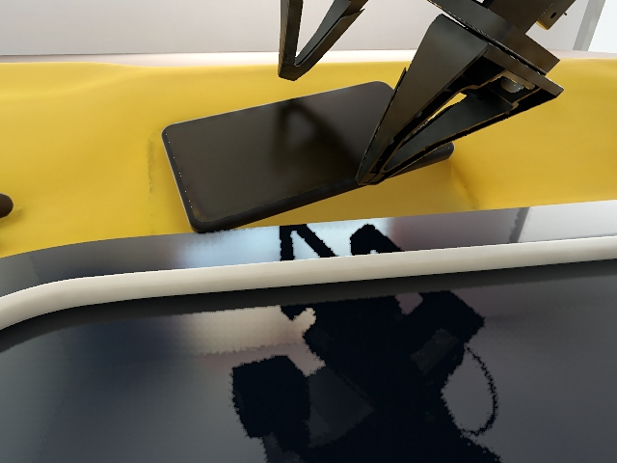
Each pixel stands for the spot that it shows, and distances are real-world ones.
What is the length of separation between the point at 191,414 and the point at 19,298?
0.07 meters

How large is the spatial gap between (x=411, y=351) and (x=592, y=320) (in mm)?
61

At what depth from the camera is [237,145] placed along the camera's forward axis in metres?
0.18

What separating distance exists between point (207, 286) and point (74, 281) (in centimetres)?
4.3

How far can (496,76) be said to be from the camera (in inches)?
4.26

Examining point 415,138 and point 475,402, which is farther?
point 415,138

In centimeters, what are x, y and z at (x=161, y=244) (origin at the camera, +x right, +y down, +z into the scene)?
(-6.4, 0.4, 14.2)

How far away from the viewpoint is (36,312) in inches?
4.13

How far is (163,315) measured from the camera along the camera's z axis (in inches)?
4.34

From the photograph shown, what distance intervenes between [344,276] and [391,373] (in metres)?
0.04

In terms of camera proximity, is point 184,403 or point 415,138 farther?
point 415,138

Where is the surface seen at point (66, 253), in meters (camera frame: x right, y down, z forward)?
(-0.101, 0.008, 0.133)

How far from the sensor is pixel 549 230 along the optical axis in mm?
167

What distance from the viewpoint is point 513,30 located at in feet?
0.30

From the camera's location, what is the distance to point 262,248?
0.14 meters

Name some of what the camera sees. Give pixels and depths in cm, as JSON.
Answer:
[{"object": "black phone", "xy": [260, 180], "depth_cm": 17.0}]

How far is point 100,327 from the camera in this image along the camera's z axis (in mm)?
105

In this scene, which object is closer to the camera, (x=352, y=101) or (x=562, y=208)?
(x=562, y=208)
